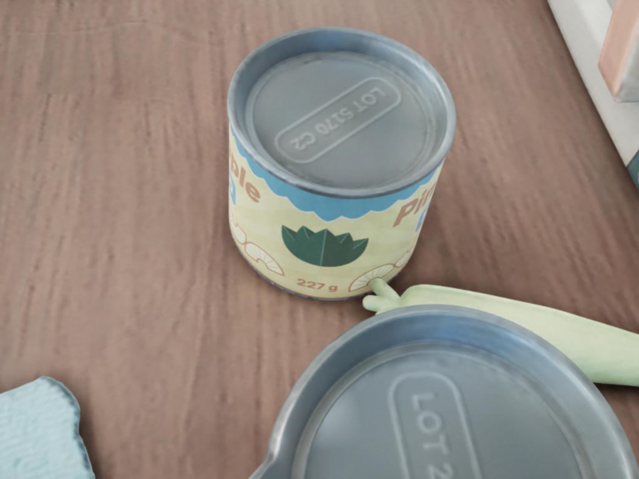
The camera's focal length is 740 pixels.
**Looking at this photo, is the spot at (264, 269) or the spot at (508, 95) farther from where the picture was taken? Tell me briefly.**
The spot at (508, 95) is more distant.

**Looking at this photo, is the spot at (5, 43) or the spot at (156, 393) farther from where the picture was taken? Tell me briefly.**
The spot at (5, 43) is more distant.

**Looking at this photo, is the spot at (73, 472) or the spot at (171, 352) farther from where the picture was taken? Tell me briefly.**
The spot at (171, 352) is more distant.

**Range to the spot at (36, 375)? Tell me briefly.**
Maybe 8.5 in.

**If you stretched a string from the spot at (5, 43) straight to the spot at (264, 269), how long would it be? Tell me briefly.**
About 5.9 in.

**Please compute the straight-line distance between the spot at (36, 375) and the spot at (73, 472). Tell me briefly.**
About 1.4 in apart.

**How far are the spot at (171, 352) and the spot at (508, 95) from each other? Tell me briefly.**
Straight line: 6.8 in.

